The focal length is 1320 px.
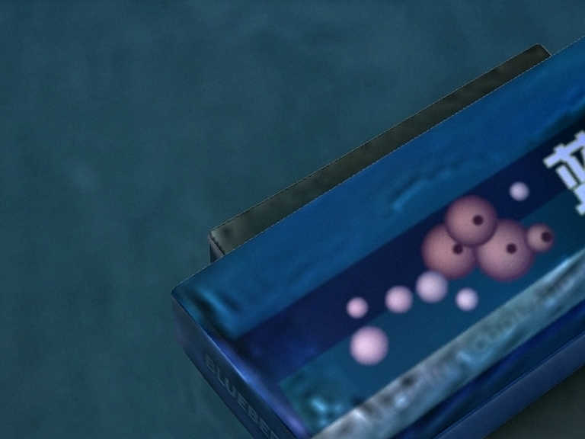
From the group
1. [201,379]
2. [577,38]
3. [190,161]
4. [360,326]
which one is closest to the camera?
[360,326]

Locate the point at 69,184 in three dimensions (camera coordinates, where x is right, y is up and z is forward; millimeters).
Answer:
(-68, 11, 404)

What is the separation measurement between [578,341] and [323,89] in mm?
177

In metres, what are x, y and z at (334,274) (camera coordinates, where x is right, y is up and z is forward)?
(0.009, -0.011, 0.273)

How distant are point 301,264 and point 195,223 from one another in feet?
0.419

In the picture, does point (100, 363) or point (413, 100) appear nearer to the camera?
point (100, 363)

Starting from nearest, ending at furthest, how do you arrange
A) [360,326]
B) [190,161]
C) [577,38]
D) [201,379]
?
[360,326] → [201,379] → [190,161] → [577,38]

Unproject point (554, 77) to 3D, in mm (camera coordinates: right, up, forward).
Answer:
(60, 32, 303)

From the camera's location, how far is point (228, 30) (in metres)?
0.438

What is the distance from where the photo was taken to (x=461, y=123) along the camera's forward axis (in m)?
0.295

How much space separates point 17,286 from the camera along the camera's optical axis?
385 millimetres

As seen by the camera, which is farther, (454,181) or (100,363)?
(100,363)

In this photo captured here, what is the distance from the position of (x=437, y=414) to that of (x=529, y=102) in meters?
0.080

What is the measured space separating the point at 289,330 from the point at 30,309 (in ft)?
0.450

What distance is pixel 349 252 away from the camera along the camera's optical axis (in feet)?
0.906

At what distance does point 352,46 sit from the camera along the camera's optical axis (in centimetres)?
43.6

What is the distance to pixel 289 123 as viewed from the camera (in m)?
0.419

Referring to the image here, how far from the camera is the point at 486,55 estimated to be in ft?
1.430

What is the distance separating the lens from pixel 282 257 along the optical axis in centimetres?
27.5

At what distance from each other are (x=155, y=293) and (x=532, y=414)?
139 mm

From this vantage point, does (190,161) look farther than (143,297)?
Yes

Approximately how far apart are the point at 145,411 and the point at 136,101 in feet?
0.352

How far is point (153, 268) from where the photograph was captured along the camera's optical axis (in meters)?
0.389
